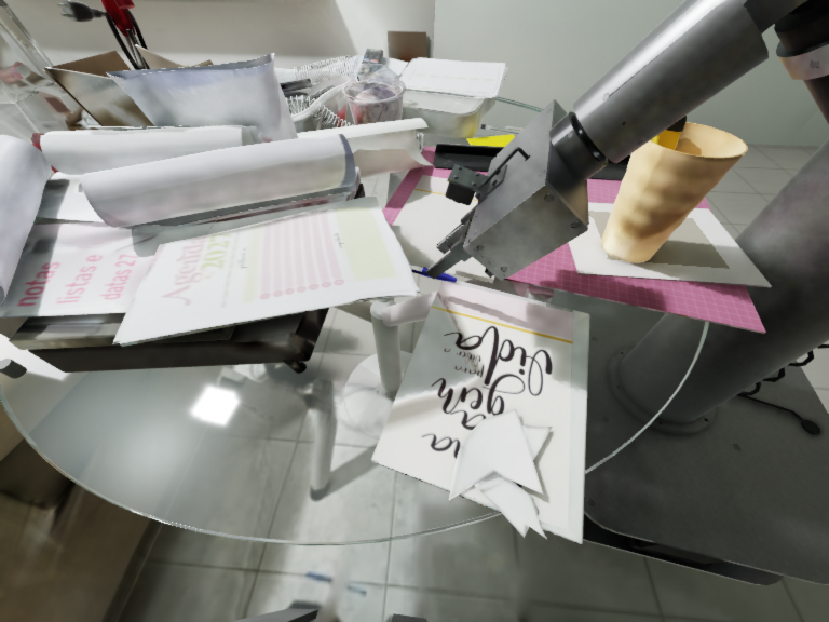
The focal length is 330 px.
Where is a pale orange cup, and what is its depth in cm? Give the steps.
Pixel: (646, 206)
Endpoints: (630, 157), (690, 211)
Apparent size = √((690 − 630)² + (211 − 157)²) = 81 px
Actual size ≈ 8.2 cm
Depth = focal length × actual size ÷ apparent size = 330 × 8.2 ÷ 81 = 33.4 cm
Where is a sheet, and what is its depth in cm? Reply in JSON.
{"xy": [462, 359], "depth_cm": 31.7}
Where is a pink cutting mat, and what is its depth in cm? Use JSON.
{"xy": [540, 272], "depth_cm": 39.5}
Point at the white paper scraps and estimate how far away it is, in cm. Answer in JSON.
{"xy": [493, 442], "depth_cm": 26.3}
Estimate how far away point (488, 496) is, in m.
0.241
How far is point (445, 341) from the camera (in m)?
0.330
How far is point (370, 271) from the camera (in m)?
0.281
